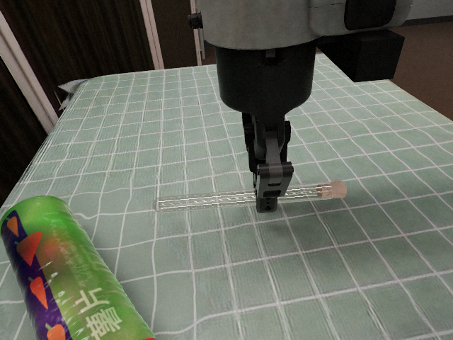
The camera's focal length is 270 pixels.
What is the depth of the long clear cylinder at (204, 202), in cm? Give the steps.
Real span ≈ 1.9 cm
Opposite edges: (203, 192), (205, 209)
Apparent span = sqrt((205 - 203)^2 + (209 - 192)^2) = 17 px
Depth = focal length * real span / apparent span = 270 * 1.9 / 17 = 30.2 cm
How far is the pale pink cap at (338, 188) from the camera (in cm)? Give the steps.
Real span ≈ 1.9 cm
Opposite edges: (337, 180), (340, 198)
Apparent span = sqrt((340 - 337)^2 + (198 - 180)^2) = 18 px
Depth = focal length * real span / apparent span = 270 * 1.9 / 18 = 28.5 cm
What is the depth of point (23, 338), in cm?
23.7
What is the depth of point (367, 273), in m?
0.265
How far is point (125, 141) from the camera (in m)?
0.477
